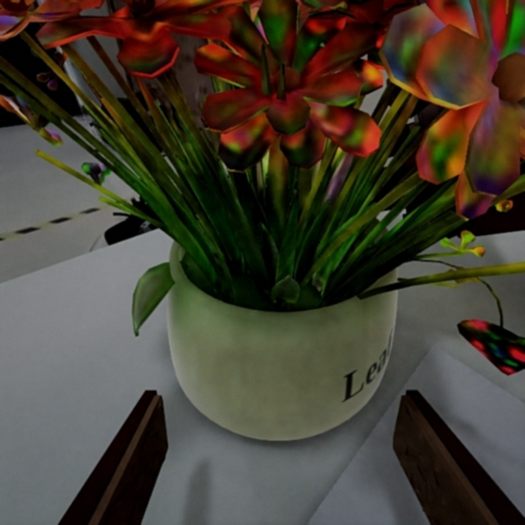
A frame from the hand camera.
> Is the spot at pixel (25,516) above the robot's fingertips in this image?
No.
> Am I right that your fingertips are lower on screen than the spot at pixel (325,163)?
Yes.
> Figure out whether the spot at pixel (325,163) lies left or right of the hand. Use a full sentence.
Compared with the jaws, the spot at pixel (325,163) is off to the right.
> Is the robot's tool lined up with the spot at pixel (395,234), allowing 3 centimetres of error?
no
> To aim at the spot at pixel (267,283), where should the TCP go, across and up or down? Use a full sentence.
To face the spot at pixel (267,283) head-on, the hand should translate 0.5 centimetres left and 4.3 centimetres up.
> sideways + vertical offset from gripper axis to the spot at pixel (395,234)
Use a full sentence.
To center the spot at pixel (395,234) on the tool axis, the gripper moves 3.3 centimetres right and 6.1 centimetres up.
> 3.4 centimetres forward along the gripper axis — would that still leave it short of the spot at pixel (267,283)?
no
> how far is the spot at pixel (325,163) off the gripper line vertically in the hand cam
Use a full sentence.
From the hand camera's perspective, the spot at pixel (325,163) is offset from the gripper centerline by 8.1 centimetres up.
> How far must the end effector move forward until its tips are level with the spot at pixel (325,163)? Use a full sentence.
Looking down the gripper's axis, the fingertips are behind the spot at pixel (325,163) by 1.3 centimetres.
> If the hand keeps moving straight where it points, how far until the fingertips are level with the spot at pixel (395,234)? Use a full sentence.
Depth-wise, along the approach, the spot at pixel (395,234) lies in front of the fingers by 0.7 centimetres.
